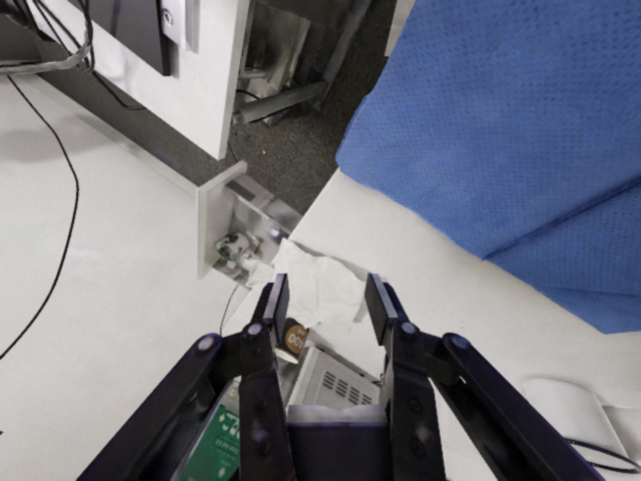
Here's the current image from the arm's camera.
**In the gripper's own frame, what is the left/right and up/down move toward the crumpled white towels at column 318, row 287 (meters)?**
Left 0.008 meters / down 0.154 meters.

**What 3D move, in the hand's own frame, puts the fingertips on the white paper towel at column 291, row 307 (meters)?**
Left 0.076 meters / down 0.275 meters / forward 0.232 meters.

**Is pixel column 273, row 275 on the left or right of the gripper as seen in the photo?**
Left.

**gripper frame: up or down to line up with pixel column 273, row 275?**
Down.

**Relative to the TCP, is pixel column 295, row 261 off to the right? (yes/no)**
No.

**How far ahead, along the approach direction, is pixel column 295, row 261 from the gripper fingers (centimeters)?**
16.7 centimeters.

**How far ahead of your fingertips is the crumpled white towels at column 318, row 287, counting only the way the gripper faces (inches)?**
6.6 inches.

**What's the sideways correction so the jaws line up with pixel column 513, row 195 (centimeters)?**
Right 15.6 centimeters.

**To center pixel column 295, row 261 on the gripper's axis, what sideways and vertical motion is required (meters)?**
Left 0.047 meters / down 0.095 meters.

